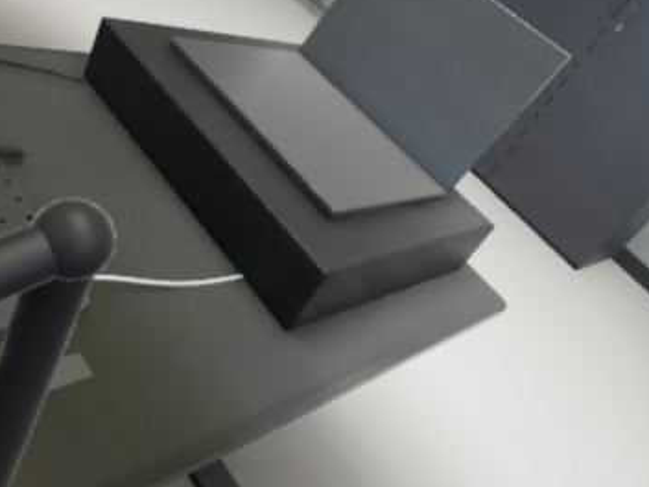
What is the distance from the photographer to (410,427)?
167.0 centimetres

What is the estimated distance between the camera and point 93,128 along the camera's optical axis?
749 mm

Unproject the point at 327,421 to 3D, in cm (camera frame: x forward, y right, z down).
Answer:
(154.7, 0.7, 42.6)

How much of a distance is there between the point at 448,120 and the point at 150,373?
514mm

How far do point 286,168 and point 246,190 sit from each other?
6.3 centimetres

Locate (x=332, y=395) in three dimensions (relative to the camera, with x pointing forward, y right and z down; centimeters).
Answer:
(61.8, 0.8, 14.6)

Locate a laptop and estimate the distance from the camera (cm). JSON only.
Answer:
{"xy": [408, 35], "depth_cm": 87.6}

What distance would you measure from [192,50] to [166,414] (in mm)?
466

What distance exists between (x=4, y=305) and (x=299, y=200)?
11.82 inches

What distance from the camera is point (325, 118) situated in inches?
32.50

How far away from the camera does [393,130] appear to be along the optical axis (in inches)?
34.63

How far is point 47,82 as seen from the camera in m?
0.773

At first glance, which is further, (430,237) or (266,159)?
(430,237)

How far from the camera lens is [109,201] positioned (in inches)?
26.21

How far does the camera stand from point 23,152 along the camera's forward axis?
63.9cm

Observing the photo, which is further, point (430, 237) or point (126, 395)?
point (430, 237)

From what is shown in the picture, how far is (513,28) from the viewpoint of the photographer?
2.640 feet

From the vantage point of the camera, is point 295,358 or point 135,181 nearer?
point 295,358
